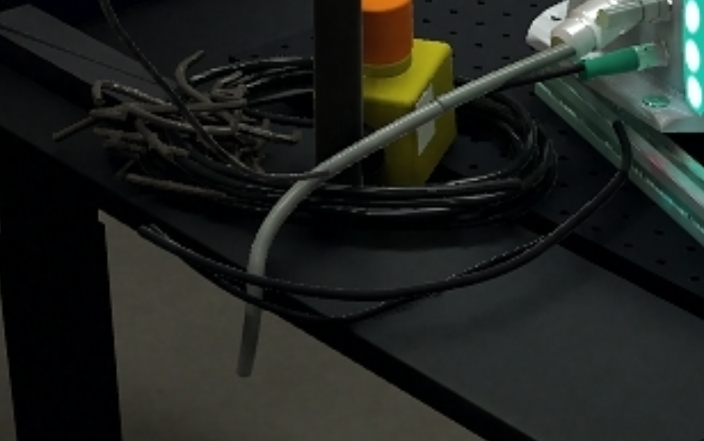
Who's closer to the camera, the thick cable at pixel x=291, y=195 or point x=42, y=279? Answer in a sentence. That would be the thick cable at pixel x=291, y=195.
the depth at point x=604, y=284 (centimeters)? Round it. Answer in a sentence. Point x=604, y=284 sits about 152cm away.
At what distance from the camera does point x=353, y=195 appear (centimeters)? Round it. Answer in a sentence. The camera is 155cm from point x=353, y=195.
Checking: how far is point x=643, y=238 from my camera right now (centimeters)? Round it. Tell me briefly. 154cm.
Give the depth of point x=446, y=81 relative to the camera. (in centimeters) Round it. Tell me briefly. 161cm or so.
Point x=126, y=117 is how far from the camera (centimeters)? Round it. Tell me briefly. Looks like 167cm.
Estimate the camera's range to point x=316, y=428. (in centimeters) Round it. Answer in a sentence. That's 285cm.
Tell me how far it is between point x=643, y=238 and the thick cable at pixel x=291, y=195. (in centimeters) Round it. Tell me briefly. About 20cm apart.
